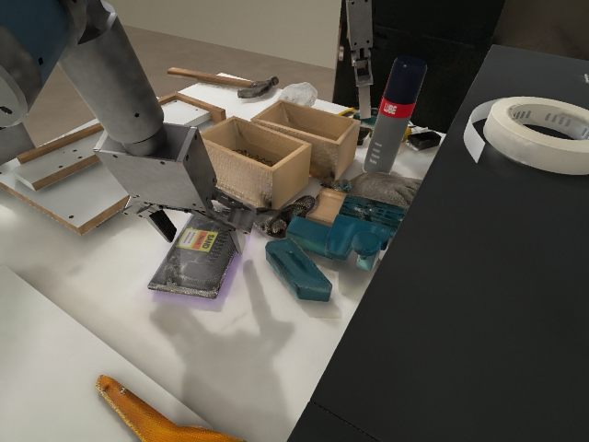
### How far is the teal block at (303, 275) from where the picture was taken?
43.8 cm

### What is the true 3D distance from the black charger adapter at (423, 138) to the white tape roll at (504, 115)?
37.1 cm

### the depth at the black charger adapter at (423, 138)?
71.5 cm

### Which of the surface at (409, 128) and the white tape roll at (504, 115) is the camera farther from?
The surface at (409, 128)

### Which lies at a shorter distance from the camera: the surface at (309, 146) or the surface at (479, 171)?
The surface at (479, 171)

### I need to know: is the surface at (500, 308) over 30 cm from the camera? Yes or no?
No

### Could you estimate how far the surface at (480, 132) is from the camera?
37.7 cm

